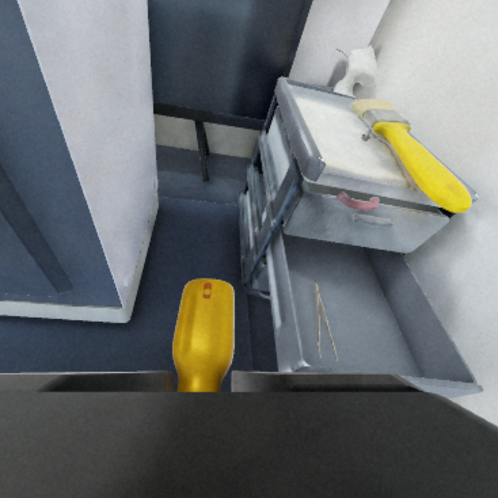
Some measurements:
1. How far back from the lens is the yellow paintbrush? Round it. Don't use digits.
five inches
2. Relative to the hand, does the yellow paintbrush fall on the left or right?
right
3. End effector frame, image vertical: up or down toward the yellow paintbrush?
up
